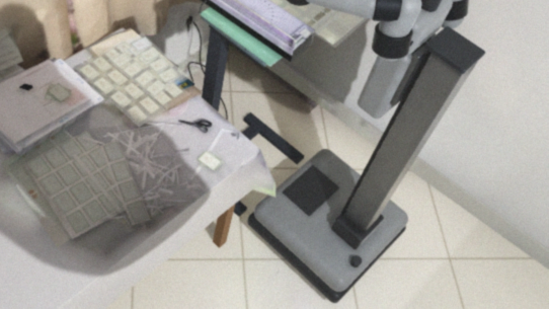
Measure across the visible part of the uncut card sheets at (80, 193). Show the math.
Real size ~ 26.0 cm
Edges: (51, 208), (129, 169)
Size in the image = sqrt((129 - 51)**2 + (208 - 169)**2) = 87 px
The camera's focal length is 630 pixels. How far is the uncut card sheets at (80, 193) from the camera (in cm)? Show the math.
Depth = focal length * real size / size in the image = 630 * 26.0 / 87 = 188.3 cm
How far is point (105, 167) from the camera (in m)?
1.960
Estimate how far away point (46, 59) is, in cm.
218.4
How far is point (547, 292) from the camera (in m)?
2.652
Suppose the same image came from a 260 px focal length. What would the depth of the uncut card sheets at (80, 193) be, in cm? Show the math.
Depth = focal length * real size / size in the image = 260 * 26.0 / 87 = 77.7 cm
